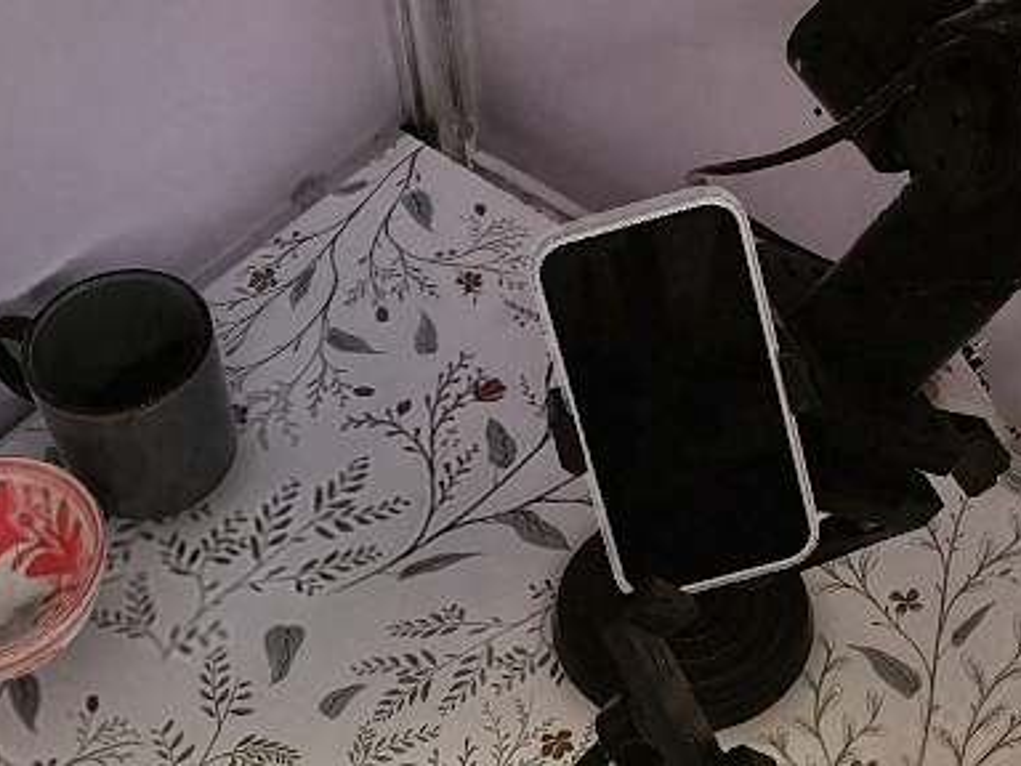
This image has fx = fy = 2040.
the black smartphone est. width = 7.3 centimetres
